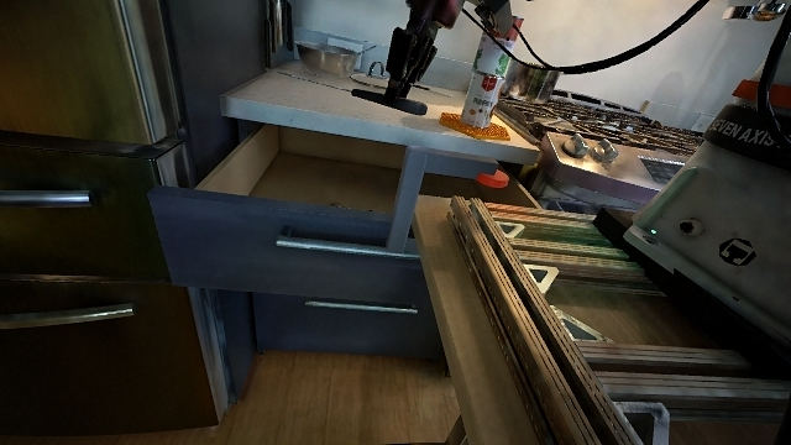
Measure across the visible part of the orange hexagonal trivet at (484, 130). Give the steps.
Actual size ≈ 16.8 cm
Edges: (440, 119), (510, 137)
Apparent size = √((510 - 440)² + (137 - 119)²) = 72 px
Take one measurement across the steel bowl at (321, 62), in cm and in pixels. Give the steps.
Actual size ≈ 16.2 cm
Edges: (299, 55), (354, 66)
Apparent size = √((354 - 299)² + (66 - 55)²) = 56 px
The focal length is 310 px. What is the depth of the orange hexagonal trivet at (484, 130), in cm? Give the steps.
Depth = focal length · actual size / apparent size = 310 · 16.8 / 72 = 72.3 cm
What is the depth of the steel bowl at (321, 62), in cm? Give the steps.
Depth = focal length · actual size / apparent size = 310 · 16.2 / 56 = 89.7 cm
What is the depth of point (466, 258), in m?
0.320
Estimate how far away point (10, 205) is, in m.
0.404
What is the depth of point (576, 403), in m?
0.174
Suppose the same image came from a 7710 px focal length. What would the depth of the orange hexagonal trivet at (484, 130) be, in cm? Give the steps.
Depth = focal length · actual size / apparent size = 7710 · 16.8 / 72 = 1799.0 cm
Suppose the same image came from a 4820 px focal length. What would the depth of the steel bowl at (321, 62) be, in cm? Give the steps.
Depth = focal length · actual size / apparent size = 4820 · 16.2 / 56 = 1394.4 cm
